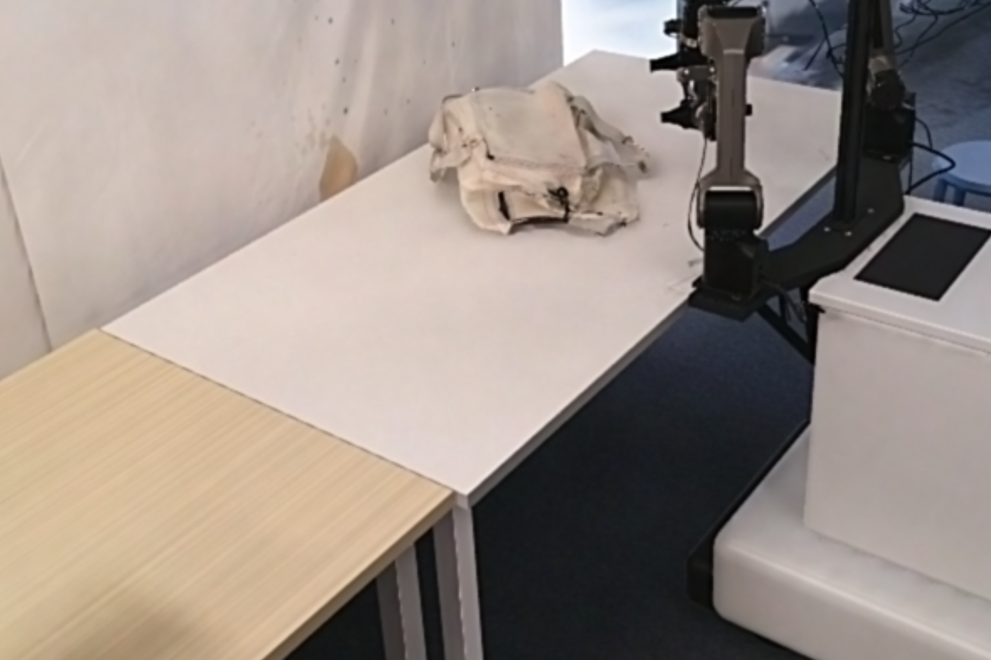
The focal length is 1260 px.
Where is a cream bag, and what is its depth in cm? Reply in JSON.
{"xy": [515, 174], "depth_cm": 218.6}
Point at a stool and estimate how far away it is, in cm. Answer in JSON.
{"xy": [973, 174], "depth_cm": 295.5}
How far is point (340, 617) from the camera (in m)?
2.45
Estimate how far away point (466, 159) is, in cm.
223.3
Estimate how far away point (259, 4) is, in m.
2.19
